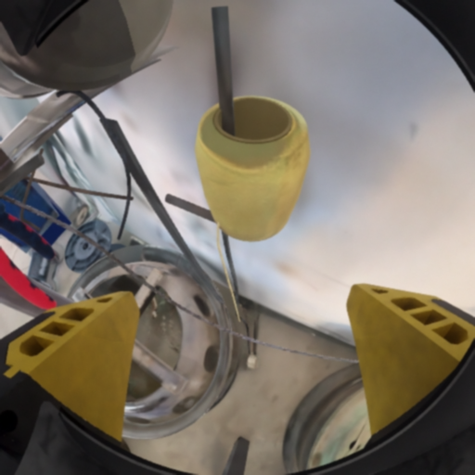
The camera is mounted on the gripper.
(1) For the gripper to line up with the thin cord at (220, 327), what vertical move in the tool frame is needed? Reply in plain English.
Solution: Target offset 20.8 cm down.
(2) how far point (157, 52) from gripper fingers
Reply in plain English.
Solution: The gap is 20.5 cm.
(3) What's the approach distance from the fingertips to the thin cord at (220, 327)? Reply in plain English.
Solution: Roughly 14.9 cm.
(4) Relative to my fingertips, how far to the side is the thin cord at (220, 327)? Reply in plain English.
Solution: 2.7 cm left, roughly.
(5) how far point (227, 190) from gripper fingers
Reply in plain English.
Solution: I estimate 6.9 cm.
(6) left/right + up/down from the gripper's centerline to point (97, 18)
Reply in plain English.
Solution: 8.0 cm left and 13.9 cm up in the tool frame.
(7) What distance is point (97, 18) from the camera at? Reply in plain English.
Solution: Looks like 7.7 cm.
